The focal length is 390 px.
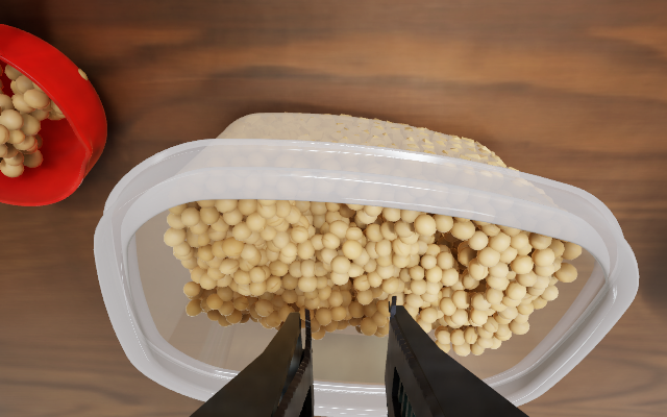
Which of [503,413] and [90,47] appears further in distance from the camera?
[90,47]

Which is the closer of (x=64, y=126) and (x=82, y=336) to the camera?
(x=64, y=126)

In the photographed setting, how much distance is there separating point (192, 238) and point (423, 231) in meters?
0.080

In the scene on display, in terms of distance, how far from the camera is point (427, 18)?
0.140 metres

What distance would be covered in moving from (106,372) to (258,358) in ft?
0.840

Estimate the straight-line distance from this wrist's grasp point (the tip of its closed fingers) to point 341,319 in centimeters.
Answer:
2.5

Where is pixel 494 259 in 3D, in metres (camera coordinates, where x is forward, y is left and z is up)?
(0.124, -0.051, -0.016)

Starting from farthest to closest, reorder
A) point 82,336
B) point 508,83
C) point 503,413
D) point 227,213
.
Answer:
1. point 82,336
2. point 508,83
3. point 227,213
4. point 503,413

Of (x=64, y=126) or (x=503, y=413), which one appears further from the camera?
(x=64, y=126)

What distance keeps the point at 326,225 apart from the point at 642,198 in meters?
0.156

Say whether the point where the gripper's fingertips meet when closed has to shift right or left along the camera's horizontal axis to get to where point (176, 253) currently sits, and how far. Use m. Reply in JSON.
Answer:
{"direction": "left", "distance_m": 0.061}

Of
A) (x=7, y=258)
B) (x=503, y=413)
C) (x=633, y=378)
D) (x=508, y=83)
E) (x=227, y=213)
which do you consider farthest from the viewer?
(x=633, y=378)

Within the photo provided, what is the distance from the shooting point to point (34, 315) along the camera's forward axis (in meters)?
0.248

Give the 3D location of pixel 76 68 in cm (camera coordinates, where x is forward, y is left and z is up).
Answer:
(14.1, 9.3, 5.0)

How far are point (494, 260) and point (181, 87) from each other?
0.132 metres

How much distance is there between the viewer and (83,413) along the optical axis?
1.089 feet

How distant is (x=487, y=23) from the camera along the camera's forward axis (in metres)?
0.141

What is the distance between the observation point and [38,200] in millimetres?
155

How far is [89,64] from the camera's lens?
5.91 inches

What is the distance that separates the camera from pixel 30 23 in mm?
141

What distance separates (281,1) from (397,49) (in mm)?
45

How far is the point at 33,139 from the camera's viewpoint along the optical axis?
144 millimetres

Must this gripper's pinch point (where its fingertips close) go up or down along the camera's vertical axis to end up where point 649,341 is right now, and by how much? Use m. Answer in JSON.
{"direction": "down", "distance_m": 0.049}

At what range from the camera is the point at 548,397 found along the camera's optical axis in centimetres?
31.2

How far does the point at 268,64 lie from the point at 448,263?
101 millimetres

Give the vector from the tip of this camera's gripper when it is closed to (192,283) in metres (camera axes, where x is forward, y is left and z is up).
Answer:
(0.016, 0.062, 0.010)

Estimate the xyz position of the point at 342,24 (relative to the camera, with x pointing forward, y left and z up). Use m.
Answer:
(0.141, -0.003, 0.066)
